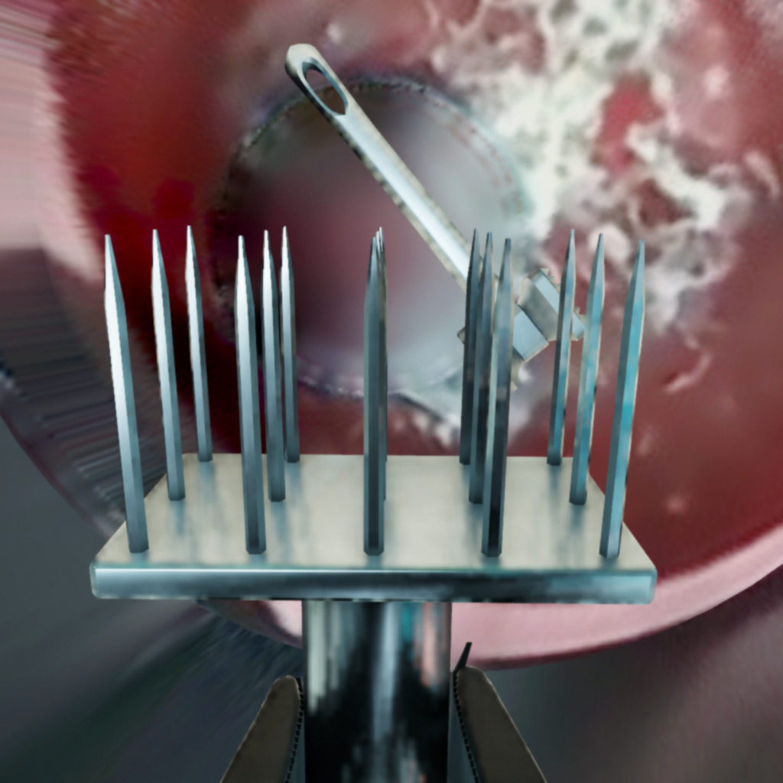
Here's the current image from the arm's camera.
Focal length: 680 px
What's the along-axis gap between the gripper tips and the long handled utensil @ (x=372, y=143)? Round it.
=> Roughly 0.34 m.
Looking at the wrist camera feed, what's the up/down separation between the long handled utensil @ (x=372, y=143) and the gripper's pointing line? Round it.
=> Go 0.03 m up.
